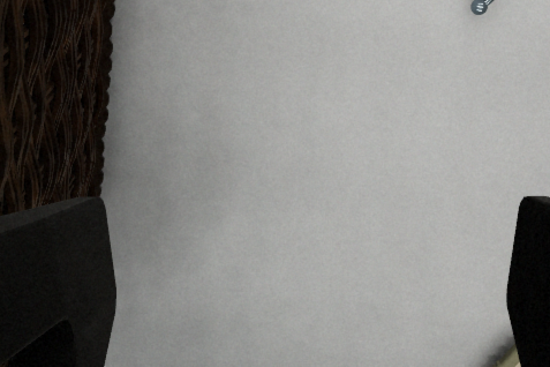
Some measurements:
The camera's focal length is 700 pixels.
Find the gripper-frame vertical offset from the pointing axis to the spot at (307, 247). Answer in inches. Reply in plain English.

The TCP, moving up or down in gripper coordinates to center on the spot at (307, 247), needs to go 3.8 inches down.

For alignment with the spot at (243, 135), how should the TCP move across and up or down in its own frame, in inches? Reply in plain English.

In the gripper's own frame, pointing the fingers straight at the spot at (243, 135) calls for a shift of 0.8 inches to the left and 2.0 inches down.

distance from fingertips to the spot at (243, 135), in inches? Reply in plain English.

Distance from the claw tips to the spot at (243, 135) is estimated at 6.4 inches.

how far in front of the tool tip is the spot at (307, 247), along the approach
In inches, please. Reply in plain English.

Moving straight along its axis, the tool tip reaches the level of the spot at (307, 247) after 6.0 inches.

